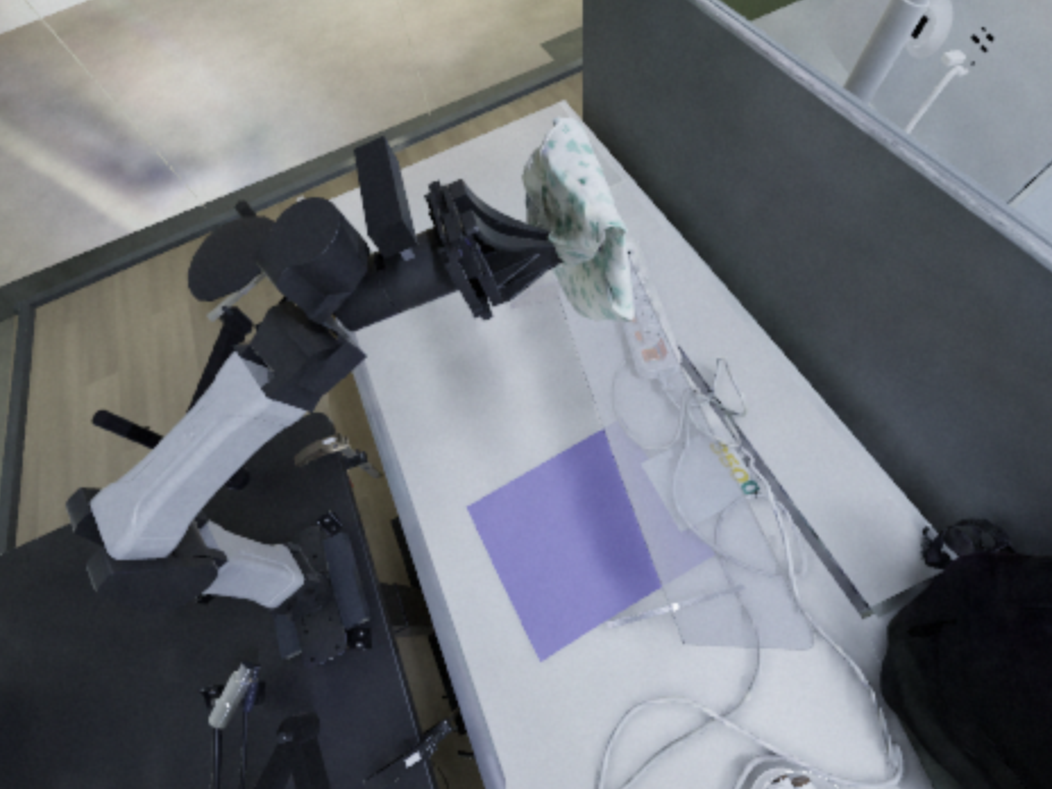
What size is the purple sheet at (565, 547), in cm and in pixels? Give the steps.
Actual size ≈ 24.5 cm
Edge pixels: (501, 580), (634, 514)
Size in pixels = √((634 - 501)² + (580 - 514)²) = 148 px
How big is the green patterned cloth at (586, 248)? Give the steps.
Actual size ≈ 17.0 cm
Edge pixels: (541, 144), (617, 321)
Size in pixels = √((617 - 541)² + (321 - 144)²) = 193 px
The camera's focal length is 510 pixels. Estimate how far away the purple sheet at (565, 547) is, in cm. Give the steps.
Depth = focal length · actual size / size in pixels = 510 · 24.5 / 148 = 84.4 cm
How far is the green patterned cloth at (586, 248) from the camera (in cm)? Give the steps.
Depth = focal length · actual size / size in pixels = 510 · 17.0 / 193 = 44.9 cm
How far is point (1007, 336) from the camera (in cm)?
58.3
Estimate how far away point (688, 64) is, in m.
0.899
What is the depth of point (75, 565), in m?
0.946
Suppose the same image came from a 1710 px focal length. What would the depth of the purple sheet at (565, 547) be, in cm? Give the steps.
Depth = focal length · actual size / size in pixels = 1710 · 24.5 / 148 = 283.1 cm
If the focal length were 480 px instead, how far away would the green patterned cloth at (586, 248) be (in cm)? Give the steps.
Depth = focal length · actual size / size in pixels = 480 · 17.0 / 193 = 42.3 cm
